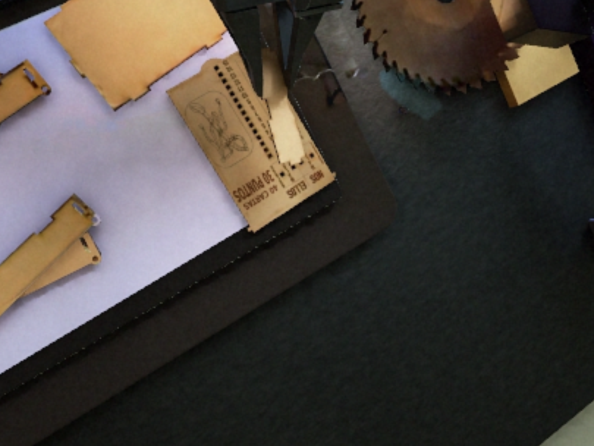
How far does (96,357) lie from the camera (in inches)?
14.58

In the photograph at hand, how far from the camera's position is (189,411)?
413 millimetres

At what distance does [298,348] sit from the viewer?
0.439m

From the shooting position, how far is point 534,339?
0.514 m

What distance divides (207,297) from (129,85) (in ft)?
0.593

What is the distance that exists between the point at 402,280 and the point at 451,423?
0.513 feet

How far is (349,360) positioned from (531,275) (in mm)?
218

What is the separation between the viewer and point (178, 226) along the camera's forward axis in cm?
37.2

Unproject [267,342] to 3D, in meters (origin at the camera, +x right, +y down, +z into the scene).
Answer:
(-0.027, 0.109, 0.430)

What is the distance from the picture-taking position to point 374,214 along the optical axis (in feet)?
1.424

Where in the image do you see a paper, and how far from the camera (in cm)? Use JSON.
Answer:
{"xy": [140, 151], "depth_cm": 36.1}

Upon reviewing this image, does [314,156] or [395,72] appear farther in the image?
[395,72]

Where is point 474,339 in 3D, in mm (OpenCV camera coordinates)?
(180, 119, 493)

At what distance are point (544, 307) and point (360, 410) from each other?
9.01 inches

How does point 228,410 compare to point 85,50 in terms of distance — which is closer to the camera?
point 85,50

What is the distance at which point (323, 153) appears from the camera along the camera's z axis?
0.417 m

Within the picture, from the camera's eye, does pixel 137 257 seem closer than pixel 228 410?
Yes

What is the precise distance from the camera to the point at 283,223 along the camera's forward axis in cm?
39.9
